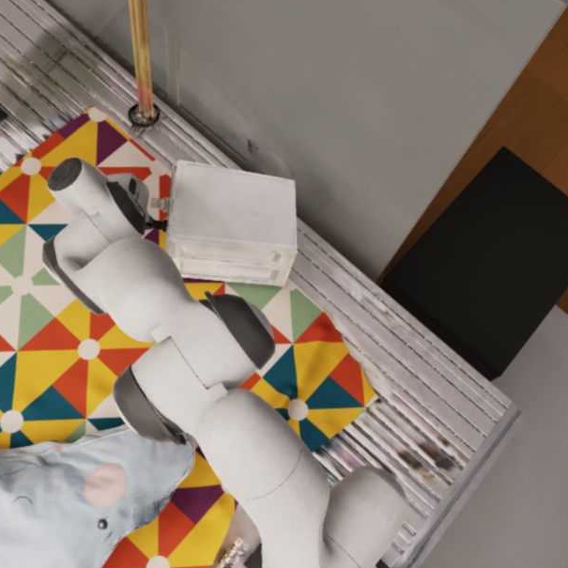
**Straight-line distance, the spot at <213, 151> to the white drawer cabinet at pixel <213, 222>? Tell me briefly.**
It comes to 0.33 meters.

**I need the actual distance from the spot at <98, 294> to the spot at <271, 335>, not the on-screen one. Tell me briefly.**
Just about 0.26 meters.

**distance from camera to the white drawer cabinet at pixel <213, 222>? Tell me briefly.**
The white drawer cabinet at pixel <213, 222> sits about 1.34 meters away.

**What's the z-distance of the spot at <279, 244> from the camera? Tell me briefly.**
Its depth is about 1.34 meters.

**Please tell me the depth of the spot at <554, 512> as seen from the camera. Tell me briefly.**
Approximately 1.76 meters.

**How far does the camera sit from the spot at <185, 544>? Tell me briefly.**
Close to 1.30 meters.

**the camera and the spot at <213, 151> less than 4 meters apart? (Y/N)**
Y

